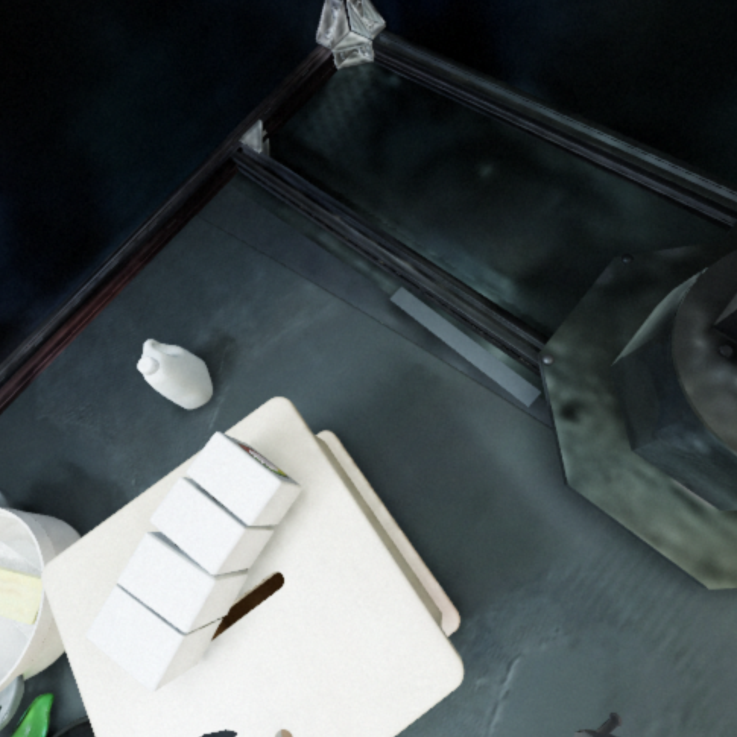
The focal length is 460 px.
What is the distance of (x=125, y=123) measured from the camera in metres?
0.351

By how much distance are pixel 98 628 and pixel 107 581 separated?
0.152 feet

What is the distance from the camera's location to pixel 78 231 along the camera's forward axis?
0.372 meters

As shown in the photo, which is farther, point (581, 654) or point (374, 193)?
point (374, 193)

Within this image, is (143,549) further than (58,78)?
No

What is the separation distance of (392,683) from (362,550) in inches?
2.02

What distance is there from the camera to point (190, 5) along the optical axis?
0.338 meters

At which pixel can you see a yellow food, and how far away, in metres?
[25, 590], 0.295 metres

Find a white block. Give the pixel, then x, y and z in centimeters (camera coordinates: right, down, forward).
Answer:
(125, 635), at (-9.4, 10.2, 17.4)

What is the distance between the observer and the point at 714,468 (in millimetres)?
229

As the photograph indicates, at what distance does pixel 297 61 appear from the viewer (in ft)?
1.467

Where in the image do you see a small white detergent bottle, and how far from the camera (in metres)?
(173,374), 0.316 metres

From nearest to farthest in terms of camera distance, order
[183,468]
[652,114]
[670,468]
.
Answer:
[183,468], [670,468], [652,114]

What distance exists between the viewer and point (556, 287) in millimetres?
349

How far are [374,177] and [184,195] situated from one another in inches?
6.68

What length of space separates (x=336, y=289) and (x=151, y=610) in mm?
261

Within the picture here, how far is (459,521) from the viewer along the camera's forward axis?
30.6cm

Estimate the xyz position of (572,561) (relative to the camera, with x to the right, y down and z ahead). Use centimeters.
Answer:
(12.4, 11.8, 29.0)

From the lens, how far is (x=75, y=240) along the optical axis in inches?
14.74

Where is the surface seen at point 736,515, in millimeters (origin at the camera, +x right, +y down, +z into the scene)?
(201, 81, 263)
